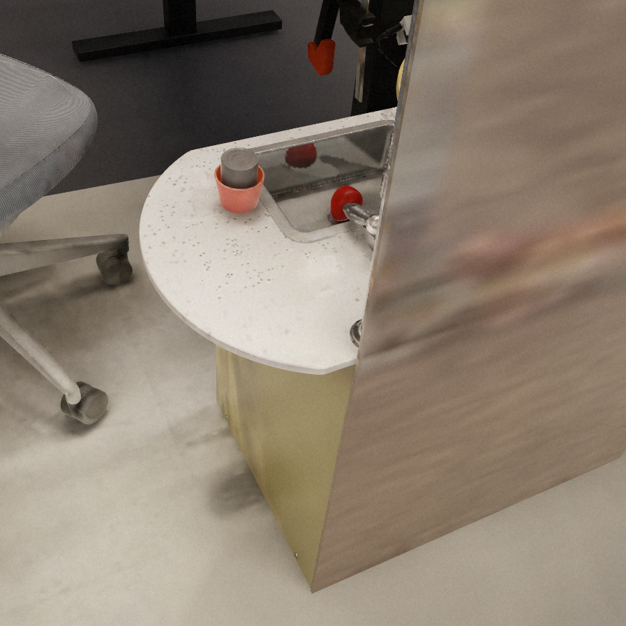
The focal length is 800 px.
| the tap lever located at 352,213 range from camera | 3.0 feet |
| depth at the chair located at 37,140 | 4.0 feet |
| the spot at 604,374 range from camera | 3.7 feet |
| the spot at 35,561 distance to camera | 4.0 feet |
